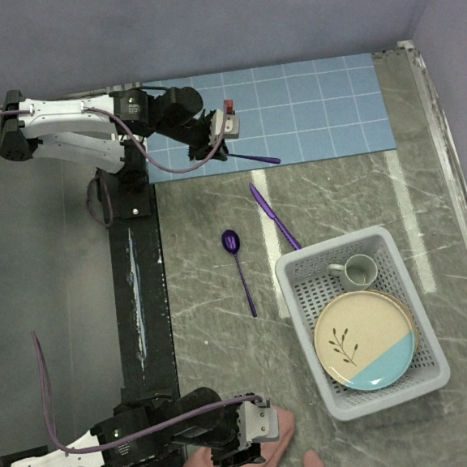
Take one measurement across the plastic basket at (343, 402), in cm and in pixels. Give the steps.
Real size ≈ 36.2 cm
Edges: (328, 239), (394, 405)
Size in pixels = √((394 - 328)² + (405 - 239)²) = 179 px
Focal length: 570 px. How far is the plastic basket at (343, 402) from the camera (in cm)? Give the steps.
Depth = focal length · real size / size in pixels = 570 · 36.2 / 179 = 115.3 cm
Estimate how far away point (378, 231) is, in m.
1.245
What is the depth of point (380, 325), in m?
1.224
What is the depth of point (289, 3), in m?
1.341
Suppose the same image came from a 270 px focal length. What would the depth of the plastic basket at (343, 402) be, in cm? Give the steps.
Depth = focal length · real size / size in pixels = 270 · 36.2 / 179 = 54.6 cm
